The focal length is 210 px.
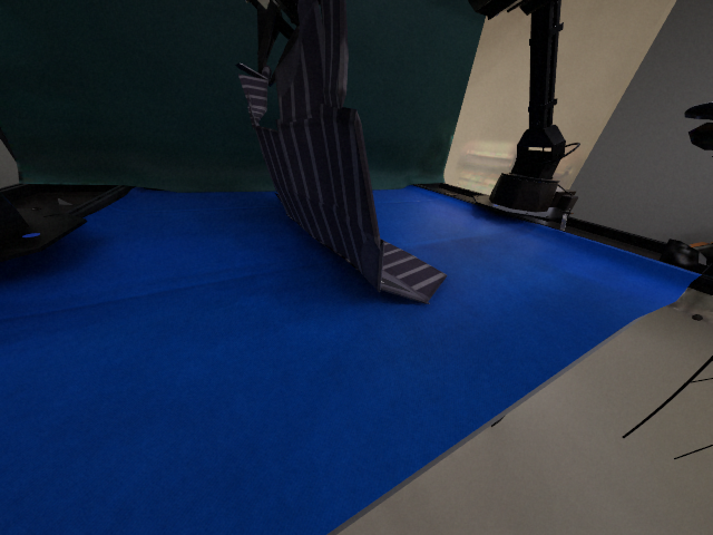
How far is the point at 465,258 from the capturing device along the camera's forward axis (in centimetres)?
35.2

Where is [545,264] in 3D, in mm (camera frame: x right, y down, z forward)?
(313, -5, 354)

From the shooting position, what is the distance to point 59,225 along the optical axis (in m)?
0.25

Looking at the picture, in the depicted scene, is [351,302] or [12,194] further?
[12,194]

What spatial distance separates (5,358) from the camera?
152 millimetres

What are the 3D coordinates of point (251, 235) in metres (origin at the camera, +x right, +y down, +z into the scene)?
(-0.176, -0.053, 0.358)

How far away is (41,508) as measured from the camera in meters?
0.10

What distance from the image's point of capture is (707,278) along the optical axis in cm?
31.9

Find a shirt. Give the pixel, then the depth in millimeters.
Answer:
[337, 208], 190 millimeters

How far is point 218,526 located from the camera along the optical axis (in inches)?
3.78

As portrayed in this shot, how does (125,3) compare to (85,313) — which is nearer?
(85,313)

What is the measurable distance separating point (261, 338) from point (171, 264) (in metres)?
0.18

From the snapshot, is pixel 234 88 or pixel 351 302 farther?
pixel 234 88

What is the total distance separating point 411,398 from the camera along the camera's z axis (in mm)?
151

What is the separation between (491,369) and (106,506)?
241mm

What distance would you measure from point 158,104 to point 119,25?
0.401ft

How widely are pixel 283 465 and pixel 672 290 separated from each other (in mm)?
541

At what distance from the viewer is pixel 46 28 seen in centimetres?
38.4
